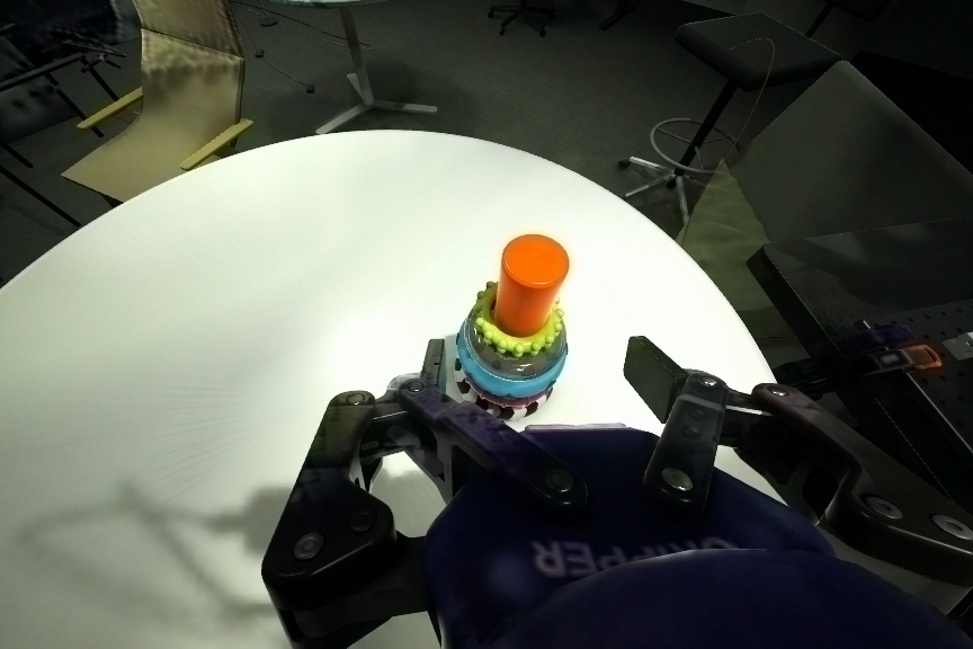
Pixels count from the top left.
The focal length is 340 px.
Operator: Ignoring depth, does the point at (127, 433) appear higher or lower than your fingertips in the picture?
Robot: In the picture, the point at (127, 433) appears lower than the fingertips.
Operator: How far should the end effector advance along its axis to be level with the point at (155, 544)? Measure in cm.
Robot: 4.4 cm or so.
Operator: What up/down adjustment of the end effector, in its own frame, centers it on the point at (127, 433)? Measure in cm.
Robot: Move 15.1 cm down.
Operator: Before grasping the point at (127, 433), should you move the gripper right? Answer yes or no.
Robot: No.
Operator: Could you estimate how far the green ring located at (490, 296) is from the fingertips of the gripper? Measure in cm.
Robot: 9.3 cm, roughly.
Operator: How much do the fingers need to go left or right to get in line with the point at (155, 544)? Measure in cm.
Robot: From here, 29.5 cm left.
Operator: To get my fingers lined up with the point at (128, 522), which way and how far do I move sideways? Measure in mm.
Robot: Roughly 325 mm left for the point at (128, 522).
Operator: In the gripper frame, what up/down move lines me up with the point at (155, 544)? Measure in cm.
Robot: Go 20.8 cm down.
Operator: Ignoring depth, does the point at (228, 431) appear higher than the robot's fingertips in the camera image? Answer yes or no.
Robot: No.
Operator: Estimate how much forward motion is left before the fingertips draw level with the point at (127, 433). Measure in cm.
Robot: Something like 11.7 cm.
